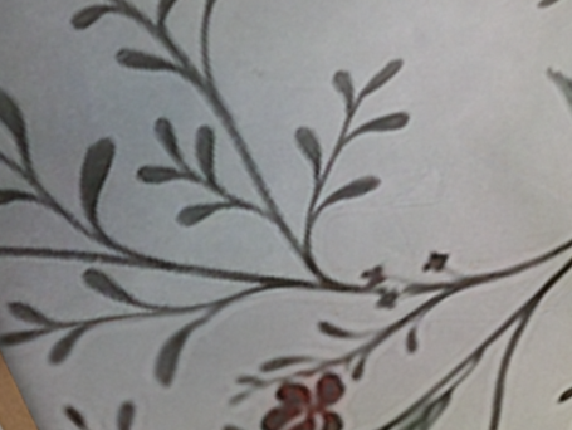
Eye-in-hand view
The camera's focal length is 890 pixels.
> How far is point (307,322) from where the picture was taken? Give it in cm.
15.4 cm
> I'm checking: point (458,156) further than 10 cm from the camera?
yes
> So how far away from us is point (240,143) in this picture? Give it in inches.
5.4 in
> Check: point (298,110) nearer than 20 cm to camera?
yes
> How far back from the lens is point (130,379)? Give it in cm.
15.0 cm
